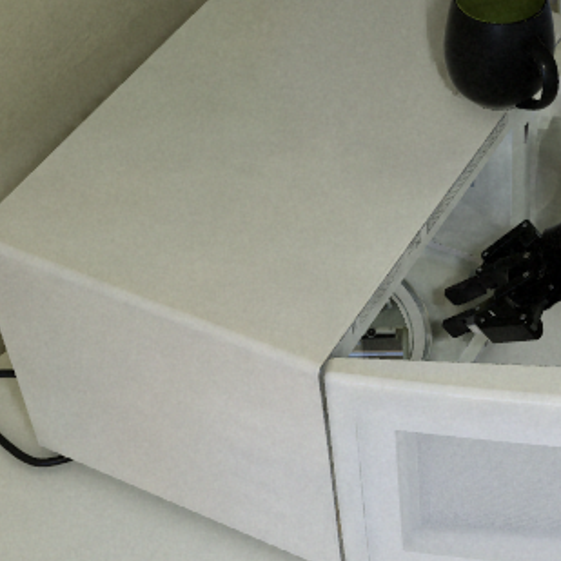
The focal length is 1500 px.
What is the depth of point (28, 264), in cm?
127.8
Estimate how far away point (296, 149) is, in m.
1.372
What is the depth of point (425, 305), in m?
1.589
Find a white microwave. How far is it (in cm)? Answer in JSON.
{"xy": [186, 206], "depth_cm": 132.0}
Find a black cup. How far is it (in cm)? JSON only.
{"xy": [518, 11], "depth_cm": 142.5}
